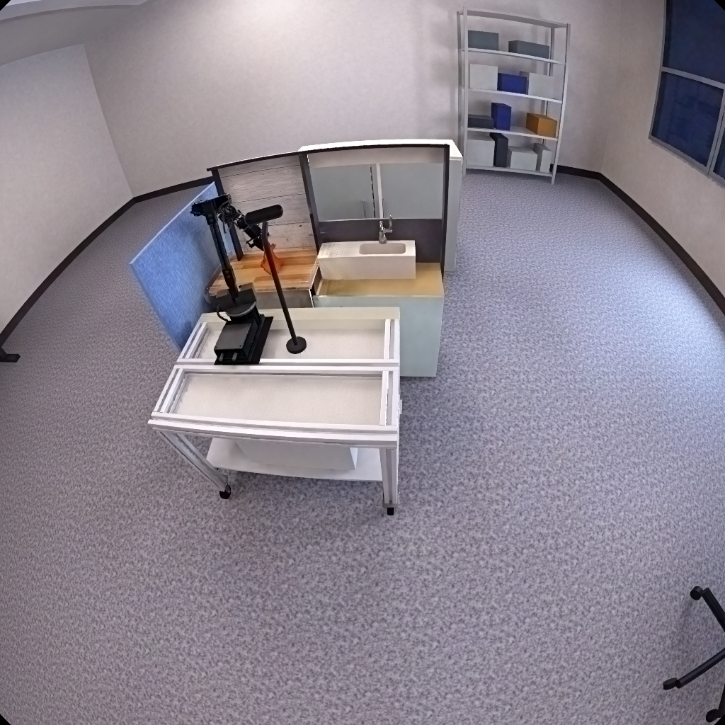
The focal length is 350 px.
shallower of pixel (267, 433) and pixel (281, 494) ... pixel (267, 433)
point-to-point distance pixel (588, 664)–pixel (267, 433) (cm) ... 126.1
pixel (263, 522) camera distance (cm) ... 112.9
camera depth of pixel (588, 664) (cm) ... 65.2
